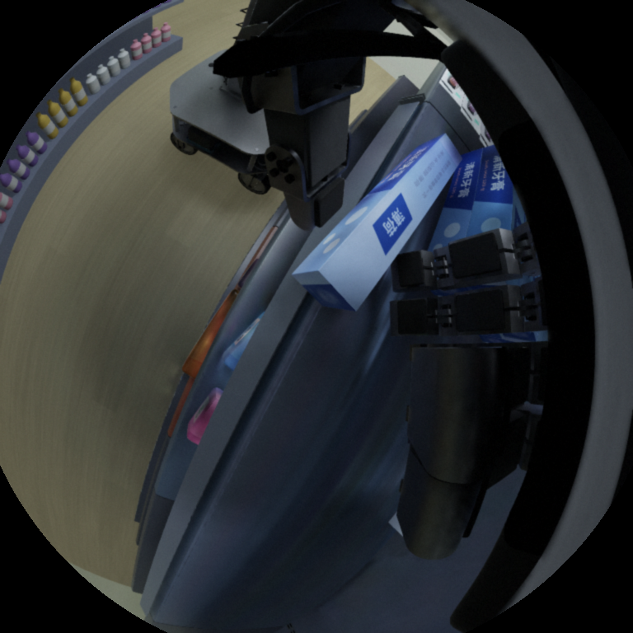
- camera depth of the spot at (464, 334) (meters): 0.12
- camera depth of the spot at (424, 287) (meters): 0.14
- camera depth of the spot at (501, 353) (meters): 0.03
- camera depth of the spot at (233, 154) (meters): 0.74
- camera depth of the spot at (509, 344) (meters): 0.06
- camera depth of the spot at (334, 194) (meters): 0.10
